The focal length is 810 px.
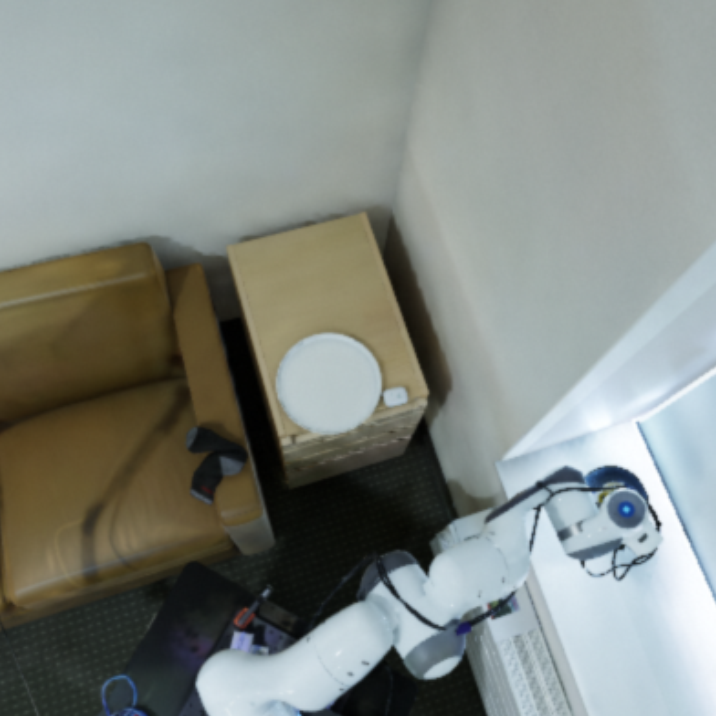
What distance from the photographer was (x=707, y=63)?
824mm

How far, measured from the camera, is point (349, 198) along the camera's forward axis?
221.2 centimetres

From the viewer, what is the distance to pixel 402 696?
5.974 feet

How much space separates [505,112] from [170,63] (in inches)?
25.34

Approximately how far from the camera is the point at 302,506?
2.67 m

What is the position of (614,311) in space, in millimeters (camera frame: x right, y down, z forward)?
(379, -70, 1182)

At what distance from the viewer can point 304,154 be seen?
194.3 cm

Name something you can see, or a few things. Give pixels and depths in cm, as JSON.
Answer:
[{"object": "white plate", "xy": [346, 395], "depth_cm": 203.7}, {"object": "dark grey socks", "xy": [218, 461], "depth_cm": 198.8}]

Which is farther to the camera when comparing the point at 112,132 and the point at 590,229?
the point at 112,132

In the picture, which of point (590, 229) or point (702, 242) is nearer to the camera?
point (702, 242)

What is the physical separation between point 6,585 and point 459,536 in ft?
3.84

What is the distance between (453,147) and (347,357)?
636 millimetres

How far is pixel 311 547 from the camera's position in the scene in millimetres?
2629

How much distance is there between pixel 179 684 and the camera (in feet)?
5.95

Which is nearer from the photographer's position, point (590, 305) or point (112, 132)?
point (590, 305)

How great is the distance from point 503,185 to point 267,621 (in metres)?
1.10

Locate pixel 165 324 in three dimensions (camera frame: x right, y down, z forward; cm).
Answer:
(-50.3, -9.2, 213.0)

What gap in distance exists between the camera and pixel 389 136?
198.0 centimetres
